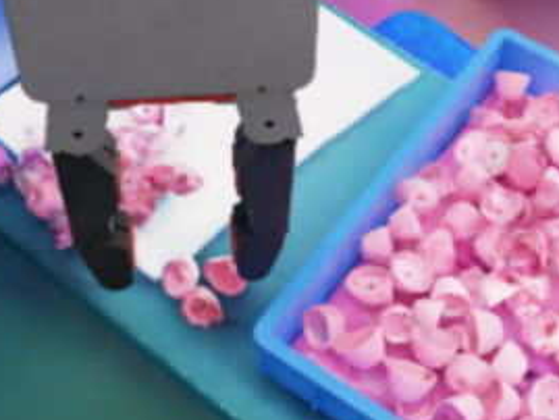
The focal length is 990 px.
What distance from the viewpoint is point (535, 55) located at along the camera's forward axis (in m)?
0.900

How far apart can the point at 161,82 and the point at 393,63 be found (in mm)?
434

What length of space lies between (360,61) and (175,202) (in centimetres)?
24.6

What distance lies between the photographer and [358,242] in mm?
824

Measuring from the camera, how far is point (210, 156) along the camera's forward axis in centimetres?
91.0

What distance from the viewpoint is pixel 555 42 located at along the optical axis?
6.588 feet

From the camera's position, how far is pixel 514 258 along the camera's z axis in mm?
820

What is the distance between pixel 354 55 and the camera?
0.987 meters

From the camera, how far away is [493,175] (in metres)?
0.857

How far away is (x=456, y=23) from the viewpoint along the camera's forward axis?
6.649ft

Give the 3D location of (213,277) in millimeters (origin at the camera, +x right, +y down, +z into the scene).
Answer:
(-56, 57, 839)

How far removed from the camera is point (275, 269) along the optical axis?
85.2 centimetres

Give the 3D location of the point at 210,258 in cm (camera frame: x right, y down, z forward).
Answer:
(-5.9, 4.2, 85.6)

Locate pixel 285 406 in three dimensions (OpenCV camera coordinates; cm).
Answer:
(0.5, 15.6, 78.2)

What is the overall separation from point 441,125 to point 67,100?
1.251 feet

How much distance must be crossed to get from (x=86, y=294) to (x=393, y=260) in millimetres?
260
